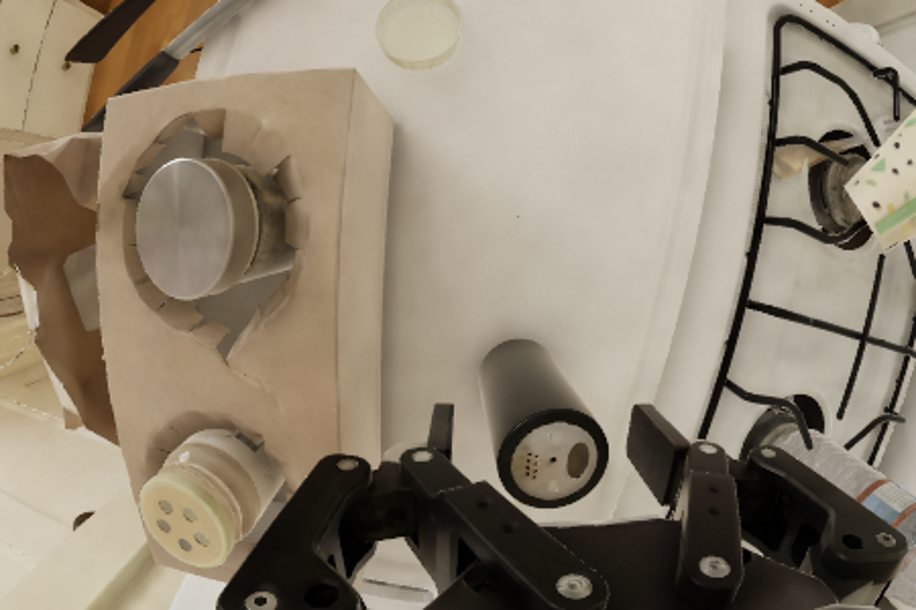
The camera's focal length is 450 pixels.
(1) In the gripper's frame of reference, is the stove grate at <762, 206> up or down from the jaws' axis, and how much?
Solution: 9.4 cm up
(2) Forward gap along the tool axis between gripper tips and the stove grate at <762, 206>?
Solution: 10.6 cm
(3) how much sideways and how much vertical for the gripper to target the surface at <701, 7>
Solution: 10.4 cm right, 20.5 cm up
(4) The gripper should point straight at the surface at <218, 153>. How far must it move in each in-plane direction?
Solution: 15.7 cm left, 11.6 cm up
(5) if the hand moves 3 cm straight ahead, does it still fall short of the surface at <701, 7>
Solution: Yes
(6) The surface at <218, 153>: how far in front of the fingers, along the direction the hand points?
Solution: 6.7 cm
(7) Check: the stove grate at <762, 206> lies to the left of the end effector?
Solution: No
